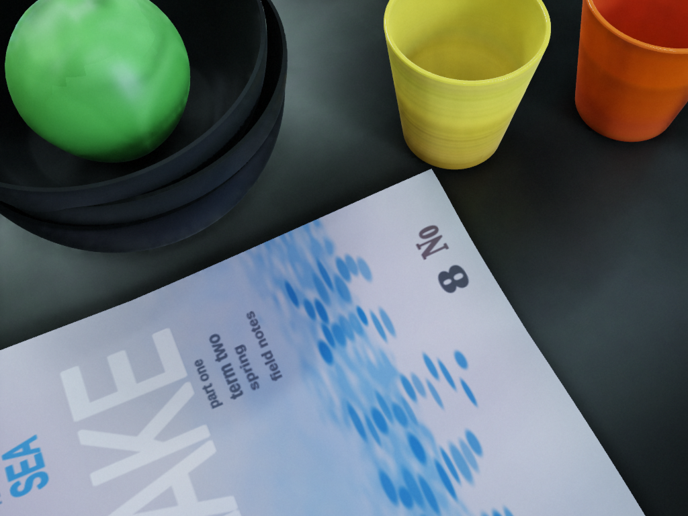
Query: Looking at this photo, would you say the green ball seen at 88,63 is nearer to the camera than the spot at pixel 320,247?
Result: Yes.
Query: 10 in: is the spot at pixel 216,168 farther than that from the camera?
Result: Yes.
Query: At what distance from the camera does the spot at pixel 478,144 appear? Report lengths in inches.
Result: The spot at pixel 478,144 sits about 15.8 in away.
